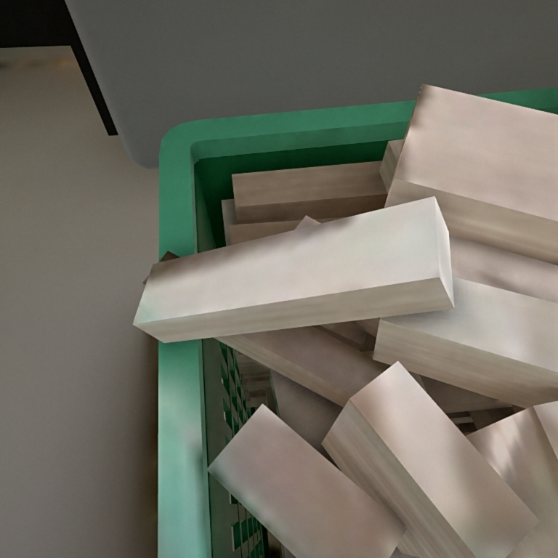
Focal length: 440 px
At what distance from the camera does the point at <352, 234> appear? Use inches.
It's 4.8 inches away.

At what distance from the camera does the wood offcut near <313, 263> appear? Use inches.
It's 4.9 inches away.

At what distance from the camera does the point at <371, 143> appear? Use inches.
It's 10.1 inches away.

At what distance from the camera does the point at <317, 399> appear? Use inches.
It's 7.3 inches away.

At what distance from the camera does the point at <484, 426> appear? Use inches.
It's 9.1 inches away.

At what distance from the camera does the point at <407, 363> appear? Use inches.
It's 5.9 inches away.

